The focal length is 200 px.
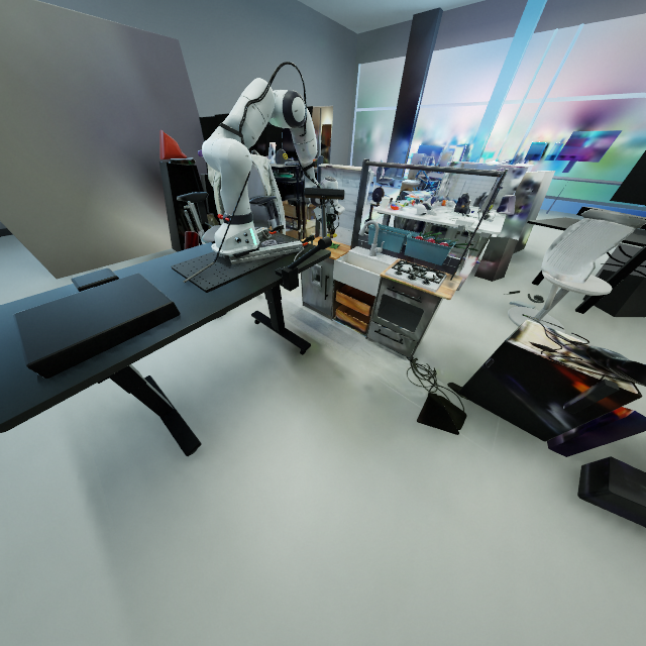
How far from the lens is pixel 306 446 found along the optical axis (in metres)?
1.034

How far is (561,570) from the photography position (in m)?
0.750

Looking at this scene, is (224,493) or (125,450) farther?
(125,450)

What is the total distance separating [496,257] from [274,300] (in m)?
2.415

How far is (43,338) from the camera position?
537 mm

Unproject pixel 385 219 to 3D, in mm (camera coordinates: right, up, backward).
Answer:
(767, 1278, -2515)

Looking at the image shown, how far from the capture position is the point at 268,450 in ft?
3.338

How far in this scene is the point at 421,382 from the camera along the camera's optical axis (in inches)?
52.06

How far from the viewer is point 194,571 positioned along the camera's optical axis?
0.730m

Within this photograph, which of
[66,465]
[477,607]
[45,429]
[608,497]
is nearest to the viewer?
[477,607]

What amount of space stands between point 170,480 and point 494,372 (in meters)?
1.645

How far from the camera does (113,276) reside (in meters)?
0.790

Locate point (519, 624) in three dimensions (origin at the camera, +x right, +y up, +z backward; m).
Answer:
(0.641, -0.983, -0.664)

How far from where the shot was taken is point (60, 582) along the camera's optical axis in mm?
706

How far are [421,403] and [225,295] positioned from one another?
1.212m

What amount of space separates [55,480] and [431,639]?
5.221 ft

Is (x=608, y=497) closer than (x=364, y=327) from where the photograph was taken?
Yes
